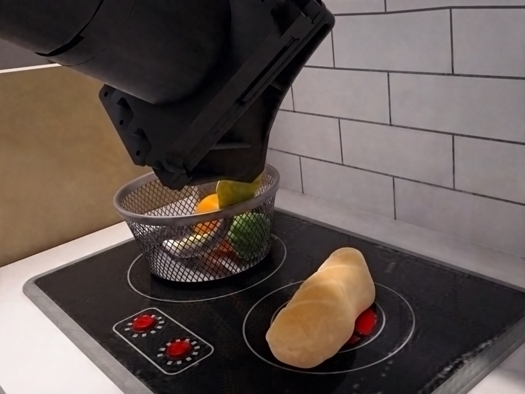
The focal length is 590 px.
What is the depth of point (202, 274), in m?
0.378
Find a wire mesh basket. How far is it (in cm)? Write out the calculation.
Location: (186, 274)
Opposite edges: (130, 231), (272, 221)
Apparent size = √((272 - 130)² + (231 - 221)²) = 142 px
Actual size ≈ 8.8 cm
Depth = focal length · actual size / apparent size = 590 · 8.8 / 142 = 36.6 cm
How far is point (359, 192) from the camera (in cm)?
45.6
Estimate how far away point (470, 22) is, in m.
0.341
